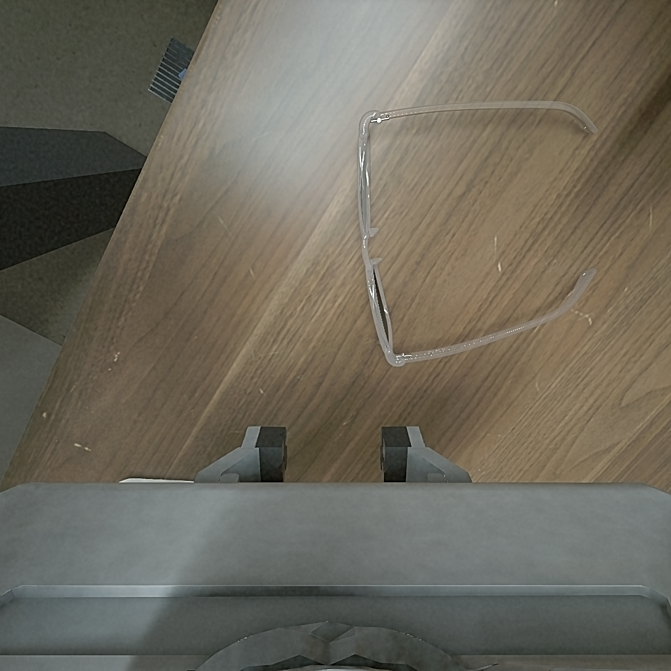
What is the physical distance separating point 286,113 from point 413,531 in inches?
9.79

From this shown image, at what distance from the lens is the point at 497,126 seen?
288 mm

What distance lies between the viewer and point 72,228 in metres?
0.84

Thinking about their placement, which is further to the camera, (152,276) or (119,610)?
(152,276)

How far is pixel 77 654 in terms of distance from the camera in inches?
3.73

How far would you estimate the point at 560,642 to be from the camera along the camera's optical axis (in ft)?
0.32

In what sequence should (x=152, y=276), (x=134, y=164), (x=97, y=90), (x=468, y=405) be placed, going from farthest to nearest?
(x=97, y=90) > (x=134, y=164) > (x=468, y=405) > (x=152, y=276)

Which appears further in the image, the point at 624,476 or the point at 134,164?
the point at 134,164

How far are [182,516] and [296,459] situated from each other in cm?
25.4

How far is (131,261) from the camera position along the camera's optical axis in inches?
12.56

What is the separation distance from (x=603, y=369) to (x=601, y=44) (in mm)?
207

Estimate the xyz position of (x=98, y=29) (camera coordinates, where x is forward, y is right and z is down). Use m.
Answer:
(1.022, -0.499, -0.644)

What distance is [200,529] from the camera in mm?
123

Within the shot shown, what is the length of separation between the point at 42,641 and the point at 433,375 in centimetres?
28.5

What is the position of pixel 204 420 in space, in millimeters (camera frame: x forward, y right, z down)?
(364, -98, 64)

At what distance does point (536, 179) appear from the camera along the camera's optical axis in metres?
0.30

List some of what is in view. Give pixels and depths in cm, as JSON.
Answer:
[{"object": "glasses", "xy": [364, 191], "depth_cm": 25.5}]

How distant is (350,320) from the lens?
1.096ft
